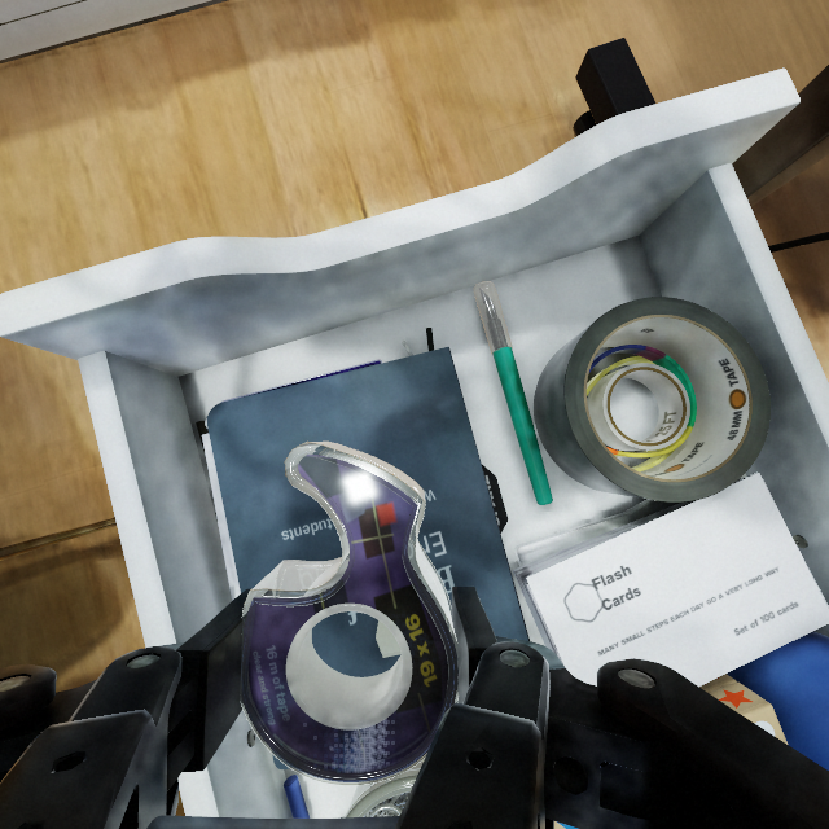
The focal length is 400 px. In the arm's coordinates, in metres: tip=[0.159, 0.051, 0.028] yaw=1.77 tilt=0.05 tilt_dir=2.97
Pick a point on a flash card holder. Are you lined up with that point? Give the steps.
Flash card holder: at (582, 531)
Spot straight below the gripper: (381, 550)
Offset right in the image ≈ 0.110 m
Offset up in the image ≈ 0.005 m
Image right, in the arm's axes = (cos(yaw), sin(yaw)) = (cos(1.77), sin(1.77)) = (-0.198, 0.980)
Image up, in the arm's axes = (-sin(yaw), cos(yaw)) = (-0.980, -0.198)
Move = offset right × image right + offset up × image up = 0.110 × (-0.198, 0.980) + 0.005 × (-0.980, -0.198) = (-0.027, 0.107) m
New position = tip + move = (0.159, 0.051) + (-0.027, 0.107) = (0.132, 0.158) m
Distance to move = √((-0.027)² + 0.107²) = 0.110 m
Lined up (within 0.02 m)? 0.110 ≥ 0.02, so no
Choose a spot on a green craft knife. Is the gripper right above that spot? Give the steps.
Green craft knife: at (507, 380)
Spot straight below the gripper: (381, 550)
Offset right in the image ≈ 0.069 m
Offset up in the image ≈ 0.090 m
Image right, in the arm's axes = (cos(yaw), sin(yaw)) = (cos(1.77), sin(1.77)) = (-0.198, 0.980)
Image up, in the arm's axes = (-sin(yaw), cos(yaw)) = (-0.980, -0.198)
Move = offset right × image right + offset up × image up = 0.069 × (-0.198, 0.980) + 0.090 × (-0.980, -0.198) = (-0.102, 0.050) m
New position = tip + move = (0.159, 0.051) + (-0.102, 0.050) = (0.057, 0.101) m
Distance to move = √((-0.102)² + 0.050²) = 0.114 m
Lined up (within 0.02 m)? 0.114 ≥ 0.02, so no
